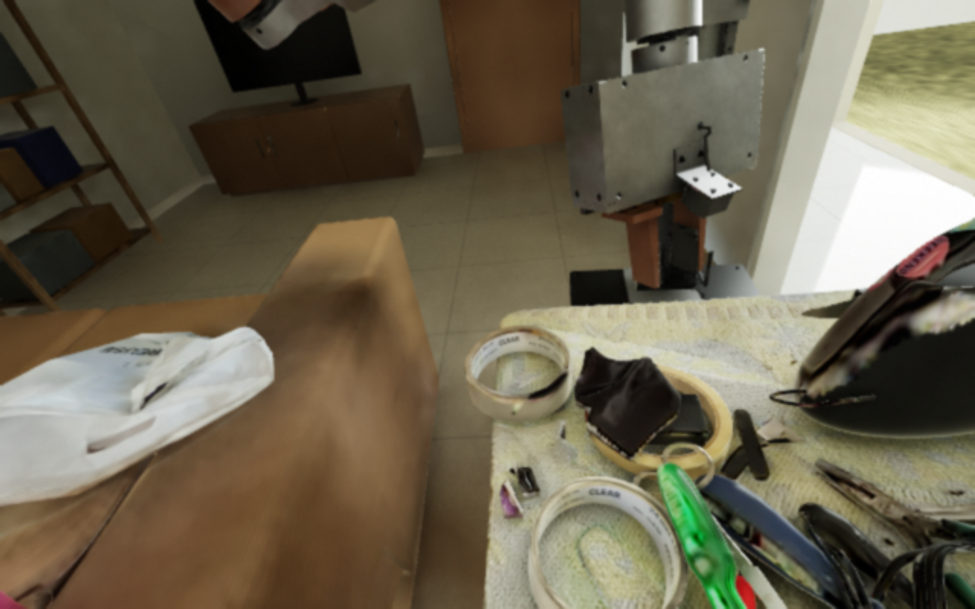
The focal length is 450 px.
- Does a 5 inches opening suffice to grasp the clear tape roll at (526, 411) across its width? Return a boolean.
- true
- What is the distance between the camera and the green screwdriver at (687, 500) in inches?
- about 10.4 inches
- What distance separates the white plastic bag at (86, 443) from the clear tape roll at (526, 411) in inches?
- about 21.1 inches
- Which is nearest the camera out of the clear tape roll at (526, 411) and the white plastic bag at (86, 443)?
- the clear tape roll
